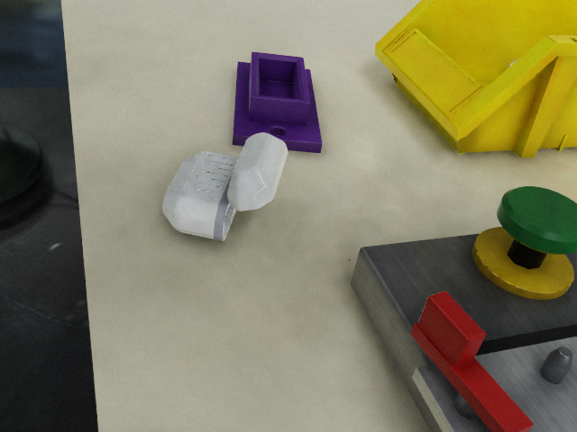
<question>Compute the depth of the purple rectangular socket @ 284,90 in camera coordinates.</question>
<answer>Approximately 40.6 centimeters.</answer>
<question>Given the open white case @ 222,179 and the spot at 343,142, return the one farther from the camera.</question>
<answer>The spot at 343,142.</answer>
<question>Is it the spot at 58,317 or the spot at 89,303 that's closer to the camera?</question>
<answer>The spot at 89,303.</answer>
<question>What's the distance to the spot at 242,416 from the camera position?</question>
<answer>Approximately 21.1 centimeters.</answer>
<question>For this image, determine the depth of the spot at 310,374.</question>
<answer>Approximately 22.9 centimeters.</answer>
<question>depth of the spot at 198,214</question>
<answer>Approximately 27.0 centimeters.</answer>
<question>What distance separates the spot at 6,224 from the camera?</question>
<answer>Approximately 135.8 centimeters.</answer>
